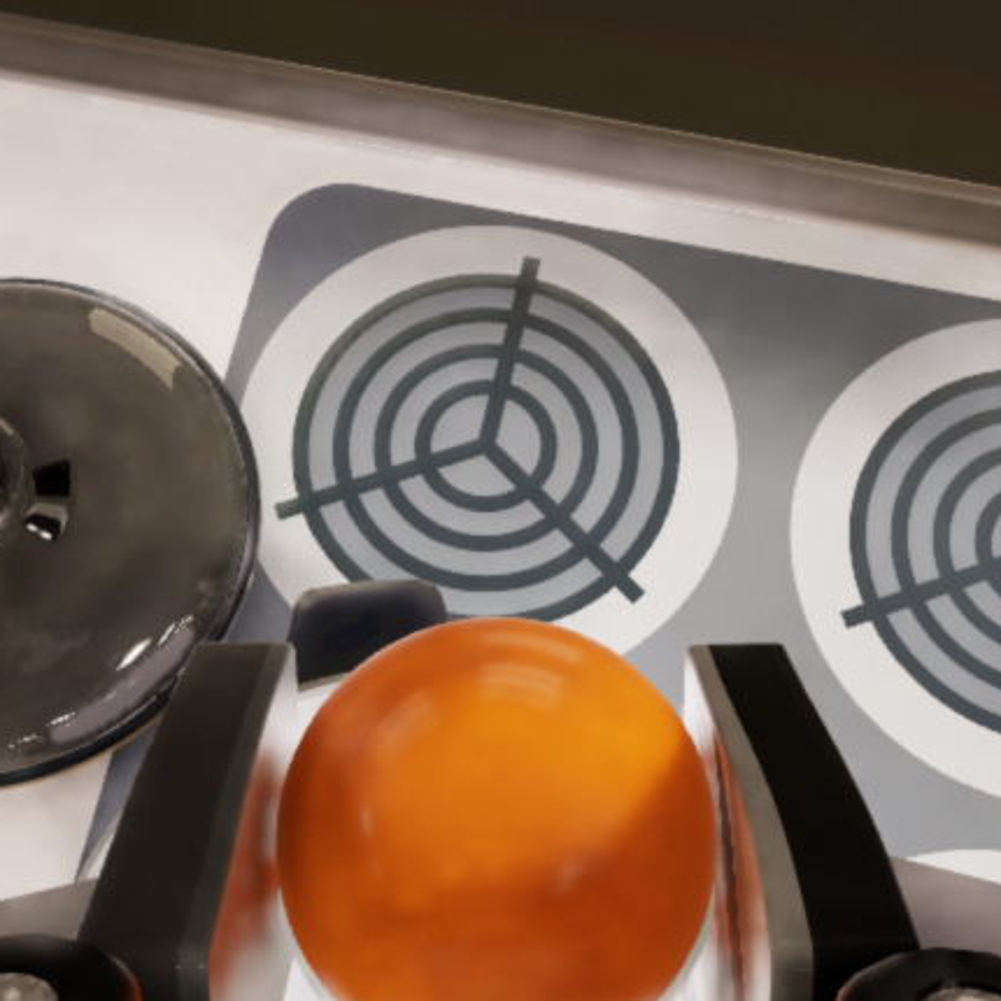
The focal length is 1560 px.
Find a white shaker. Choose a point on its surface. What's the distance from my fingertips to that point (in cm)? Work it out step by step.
Where the fingertips would meet: at (497, 769), depth ~ 11.2 cm
White shaker: at (531, 785), depth ~ 8.9 cm
Forward = object depth - fingertip depth = 8.9 - 11.2 = -2.3 cm
Right of the fingertips ~ 0.2 cm
Down from the fingertips ~ -0.4 cm
Straight-line distance = sqrt(forward**2 + right**2 + down**2) = sqrt((-2.3)**2 + 0.2**2 + (-0.4)**2) = 2.3 cm
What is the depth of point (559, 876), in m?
0.087
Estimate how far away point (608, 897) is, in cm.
8.9
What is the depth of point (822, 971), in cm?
7.3
